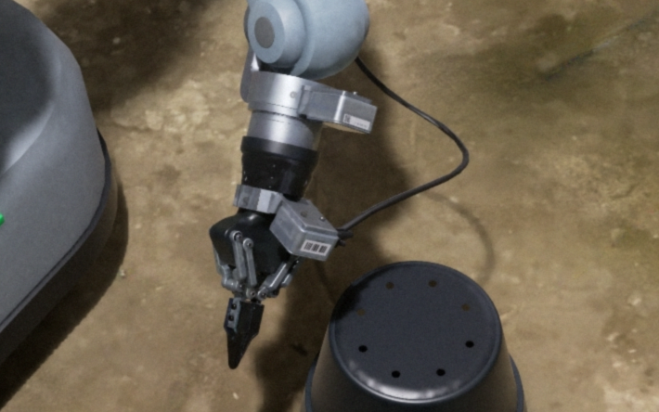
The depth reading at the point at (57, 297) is 134 cm.
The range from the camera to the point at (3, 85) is 125 cm.
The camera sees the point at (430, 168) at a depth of 154 cm.
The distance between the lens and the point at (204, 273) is 146 cm.
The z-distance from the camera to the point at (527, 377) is 137 cm.
